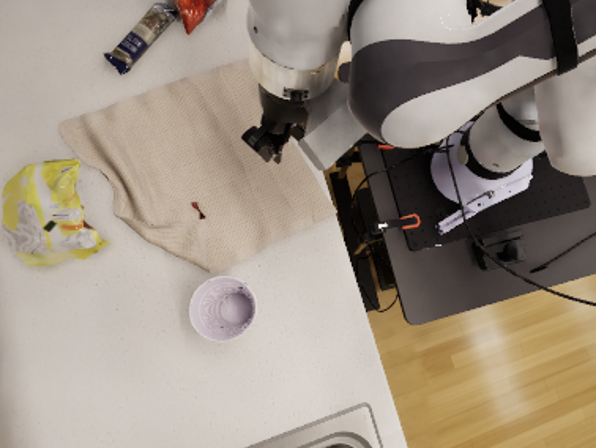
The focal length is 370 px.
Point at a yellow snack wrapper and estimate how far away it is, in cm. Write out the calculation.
Position in the image: (54, 227)
Edge pixels: (29, 164), (64, 260)
Span in the image = sqrt((64 - 29)^2 + (260 - 164)^2) = 102 px
Physical span: about 15.1 cm
Distance from the camera = focal length * physical span / span in the image = 370 * 15.1 / 102 = 54.8 cm
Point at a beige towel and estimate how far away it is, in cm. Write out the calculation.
Position in the image: (204, 220)
Edge pixels: (150, 90), (248, 258)
Span in the image = sqrt((248 - 150)^2 + (258 - 90)^2) = 194 px
Physical span: about 35.1 cm
Distance from the camera = focal length * physical span / span in the image = 370 * 35.1 / 194 = 66.9 cm
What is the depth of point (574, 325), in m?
1.697
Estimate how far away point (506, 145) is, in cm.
57.7
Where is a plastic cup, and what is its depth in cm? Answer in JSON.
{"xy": [227, 317], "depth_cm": 63.1}
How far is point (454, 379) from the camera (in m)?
1.558
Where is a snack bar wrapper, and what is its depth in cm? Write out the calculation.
Position in the image: (134, 48)
Edge pixels: (112, 66), (172, 8)
Span in the image = sqrt((172 - 112)^2 + (66 - 8)^2) = 83 px
Physical span: about 15.8 cm
Distance from the camera = focal length * physical span / span in the image = 370 * 15.8 / 83 = 70.4 cm
